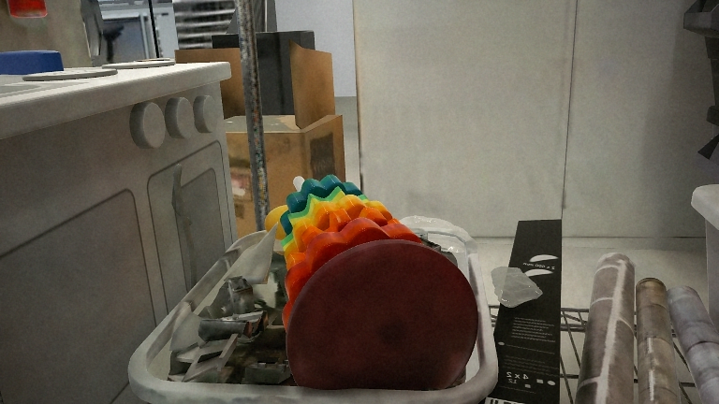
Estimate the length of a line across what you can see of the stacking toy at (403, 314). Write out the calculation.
Actual span ≈ 14.7 cm
Edge pixels: (290, 313), (478, 315)
Apparent span = sqrt((478 - 290)^2 + (315 - 313)^2) = 188 px
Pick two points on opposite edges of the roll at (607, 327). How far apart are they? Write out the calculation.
Actual span ≈ 5.1 cm
Edge pixels: (586, 327), (633, 328)
Apparent span = sqrt((633 - 586)^2 + (328 - 327)^2) = 47 px
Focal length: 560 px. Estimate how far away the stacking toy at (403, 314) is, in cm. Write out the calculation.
Depth = focal length * actual span / apparent span = 560 * 14.7 / 188 = 43.8 cm
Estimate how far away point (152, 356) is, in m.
0.487
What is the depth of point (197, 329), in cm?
52.9
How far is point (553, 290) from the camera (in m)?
0.578
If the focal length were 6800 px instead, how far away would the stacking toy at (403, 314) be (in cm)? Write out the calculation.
Depth = focal length * actual span / apparent span = 6800 * 14.7 / 188 = 531.7 cm
